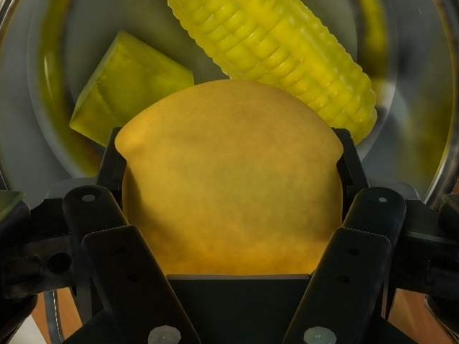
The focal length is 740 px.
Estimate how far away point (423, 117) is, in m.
0.227
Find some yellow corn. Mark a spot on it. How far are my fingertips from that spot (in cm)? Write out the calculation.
Where the fingertips would meet: pixel (230, 155), depth ≈ 22.2 cm
Yellow corn: pixel (323, 76), depth ≈ 22.8 cm
Ahead = object depth - fingertip depth = 22.8 - 22.2 = 0.6 cm
Right of the fingertips ≈ 2.9 cm
Down from the fingertips ≈ -2.4 cm
Distance = sqrt(ahead^2 + right^2 + down^2) = sqrt(0.6^2 + 2.9^2 + (-2.4)^2) = 3.8 cm
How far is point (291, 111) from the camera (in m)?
0.191
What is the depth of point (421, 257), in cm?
16.7
